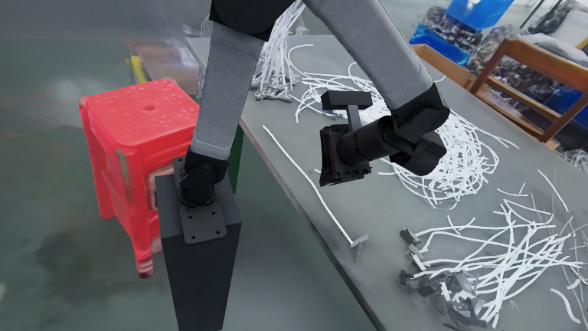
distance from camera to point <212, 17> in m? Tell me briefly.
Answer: Point <212, 17> sits about 0.287 m away.
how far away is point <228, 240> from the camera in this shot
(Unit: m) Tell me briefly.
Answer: Its depth is about 0.577 m.
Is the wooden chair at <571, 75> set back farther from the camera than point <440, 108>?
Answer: yes
